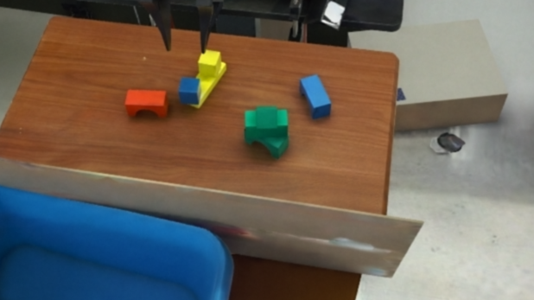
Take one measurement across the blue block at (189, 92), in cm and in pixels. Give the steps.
Physical span ≈ 3.9 cm
Endpoints: (189, 77), (189, 103)
Span in pixels = 103 - 77 = 26 px
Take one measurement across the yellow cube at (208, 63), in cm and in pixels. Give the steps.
Physical span ≈ 4.0 cm
Endpoints: (207, 76), (211, 51)
Span in pixels = sqrt((211 - 207)^2 + (76 - 51)^2) = 25 px
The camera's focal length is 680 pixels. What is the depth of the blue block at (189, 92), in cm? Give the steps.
Depth = focal length * physical span / span in pixels = 680 * 3.9 / 26 = 102.0 cm
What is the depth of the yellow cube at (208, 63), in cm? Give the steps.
Depth = focal length * physical span / span in pixels = 680 * 4.0 / 25 = 108.8 cm
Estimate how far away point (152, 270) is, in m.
1.027
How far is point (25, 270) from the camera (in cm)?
107.3
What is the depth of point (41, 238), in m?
1.063
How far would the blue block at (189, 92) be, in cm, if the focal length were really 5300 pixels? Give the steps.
Depth = focal length * physical span / span in pixels = 5300 * 3.9 / 26 = 795.0 cm
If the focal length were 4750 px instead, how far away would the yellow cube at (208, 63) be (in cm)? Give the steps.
Depth = focal length * physical span / span in pixels = 4750 * 4.0 / 25 = 760.0 cm
